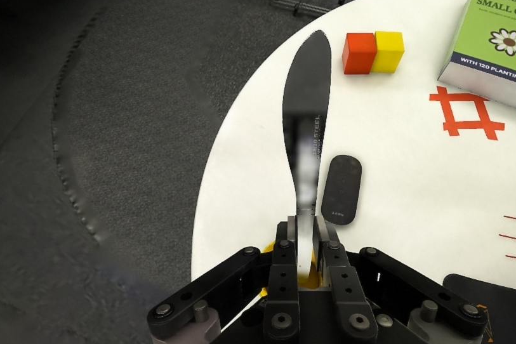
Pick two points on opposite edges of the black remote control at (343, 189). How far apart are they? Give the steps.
Physical size ≈ 5.4 cm
Edges: (324, 187), (359, 192)
Size in pixels = sqrt((359 - 324)^2 + (192 - 187)^2) = 35 px
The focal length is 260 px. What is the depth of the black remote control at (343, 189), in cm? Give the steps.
Distance = focal length * physical size / size in pixels = 260 * 5.4 / 35 = 40.1 cm
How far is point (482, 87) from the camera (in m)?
0.470
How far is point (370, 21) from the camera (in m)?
0.554
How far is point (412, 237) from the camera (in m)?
0.384
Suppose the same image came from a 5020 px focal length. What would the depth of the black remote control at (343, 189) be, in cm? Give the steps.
Distance = focal length * physical size / size in pixels = 5020 * 5.4 / 35 = 774.5 cm
